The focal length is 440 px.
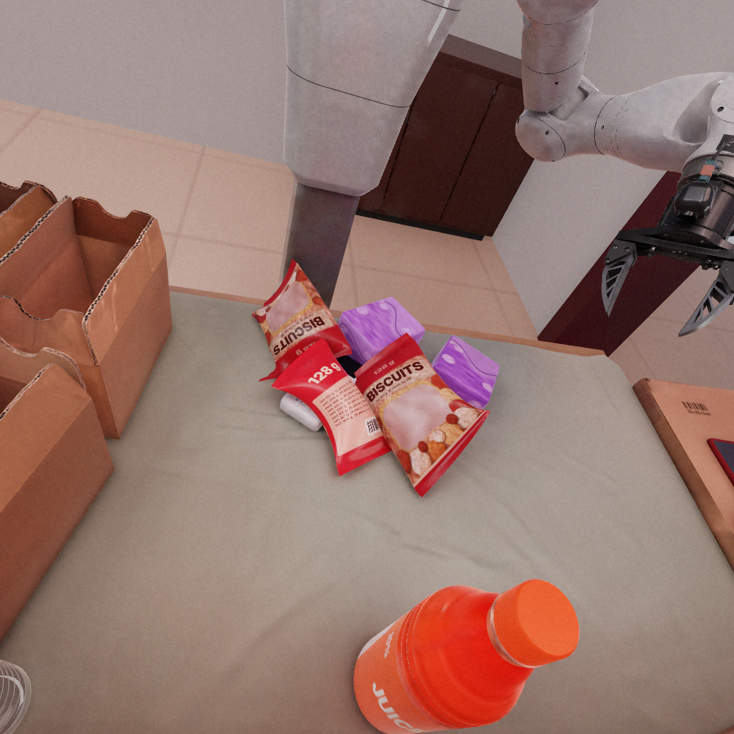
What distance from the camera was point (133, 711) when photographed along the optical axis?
390 millimetres

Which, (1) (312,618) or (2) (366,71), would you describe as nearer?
(1) (312,618)

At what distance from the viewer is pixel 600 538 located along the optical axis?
25.24 inches

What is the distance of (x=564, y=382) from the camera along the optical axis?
0.861m

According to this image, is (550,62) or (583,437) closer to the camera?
(550,62)

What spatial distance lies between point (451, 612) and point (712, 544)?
2.122ft

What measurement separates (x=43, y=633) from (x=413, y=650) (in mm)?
353

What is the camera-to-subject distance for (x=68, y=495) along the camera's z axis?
0.434 m

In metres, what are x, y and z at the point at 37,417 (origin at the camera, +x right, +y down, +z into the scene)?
(-0.272, 0.042, 0.368)

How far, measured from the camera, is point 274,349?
701 millimetres

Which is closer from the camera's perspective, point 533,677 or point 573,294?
point 533,677

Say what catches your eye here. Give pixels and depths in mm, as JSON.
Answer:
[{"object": "red snack bag", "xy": [423, 444], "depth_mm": 601}, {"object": "orange drink bottle", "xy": [463, 675], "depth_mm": 277}]

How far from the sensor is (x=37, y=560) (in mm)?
414

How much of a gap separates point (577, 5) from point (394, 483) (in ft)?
2.091

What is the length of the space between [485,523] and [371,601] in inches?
7.87

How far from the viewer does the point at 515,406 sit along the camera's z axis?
0.778m

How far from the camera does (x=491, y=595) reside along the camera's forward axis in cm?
29.1

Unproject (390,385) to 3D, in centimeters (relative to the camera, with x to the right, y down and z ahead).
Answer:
(3.5, 2.8, 64.0)
